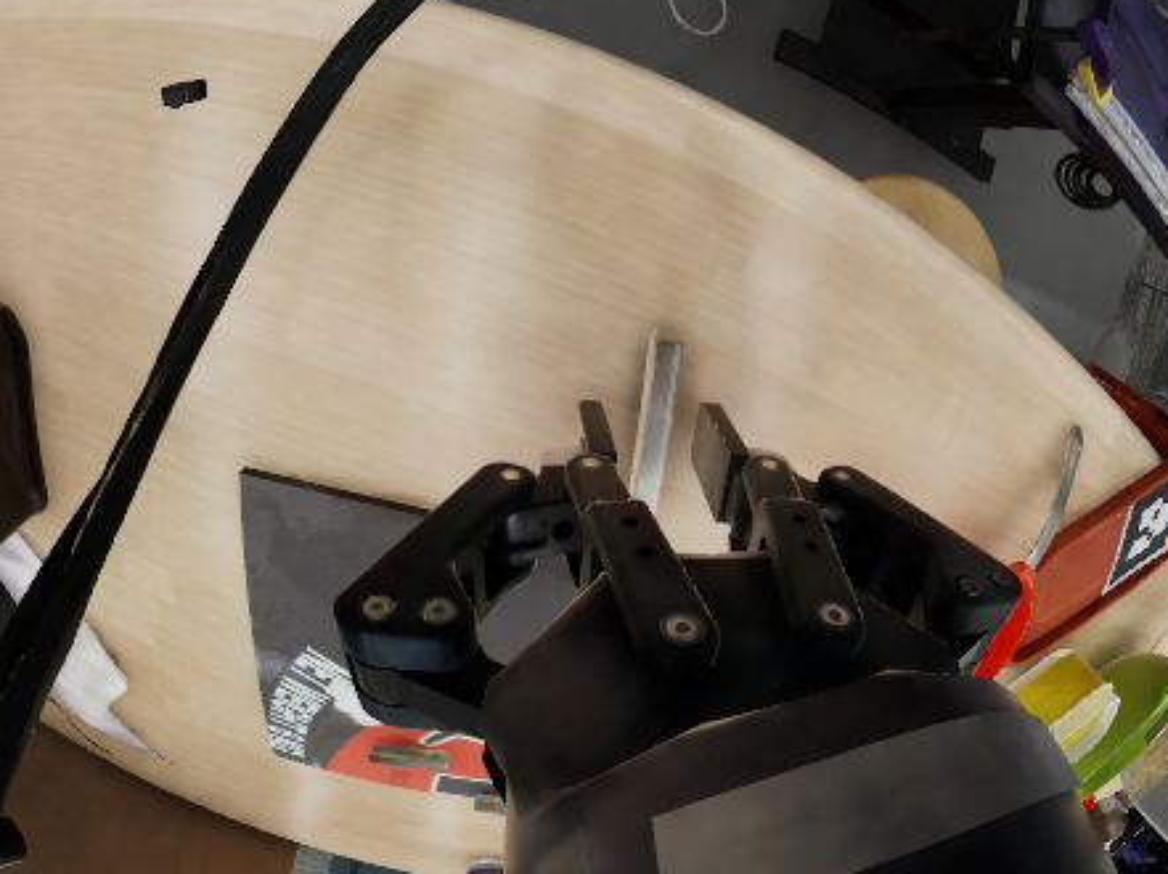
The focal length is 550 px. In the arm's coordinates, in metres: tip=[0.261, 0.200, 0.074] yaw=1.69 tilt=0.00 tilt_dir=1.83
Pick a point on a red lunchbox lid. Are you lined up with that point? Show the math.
Red lunchbox lid: pixel (1066, 602)
Going straight down, the gripper lands at: (641, 414)
Gap right in the image ≈ 0.321 m
Gap up in the image ≈ -0.128 m
Image right, in the arm's axes = (cos(yaw), sin(yaw)) = (cos(1.69), sin(1.69)) = (-0.119, 0.993)
Image up, in the arm's axes = (-sin(yaw), cos(yaw)) = (-0.993, -0.119)
Move = gap right × image right + gap up × image up = 0.321 × (-0.119, 0.993) + (-0.128) × (-0.993, -0.119) = (0.089, 0.334) m
Goal = tip + move = (0.261, 0.200) + (0.089, 0.334) = (0.350, 0.534) m
Length of the move = √(0.089² + 0.334²) = 0.346 m
Lined up (within 0.02 m)? 0.346 ≥ 0.02, so no
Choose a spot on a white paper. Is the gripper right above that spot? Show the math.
White paper: pixel (99, 681)
Going straight down, the gripper lands at: (641, 414)
Gap right in the image ≈ -0.335 m
Gap up in the image ≈ -0.204 m
Image right, in the arm's axes = (cos(yaw), sin(yaw)) = (cos(1.69), sin(1.69)) = (-0.119, 0.993)
Image up, in the arm's axes = (-sin(yaw), cos(yaw)) = (-0.993, -0.119)
Move = gap right × image right + gap up × image up = -0.335 × (-0.119, 0.993) + (-0.204) × (-0.993, -0.119) = (0.242, -0.308) m
Goal = tip + move = (0.261, 0.200) + (0.242, -0.308) = (0.503, -0.108) m
Length of the move = √(0.242² + (-0.308)²) = 0.392 m
Lined up (within 0.02 m)? 0.392 ≥ 0.02, so no
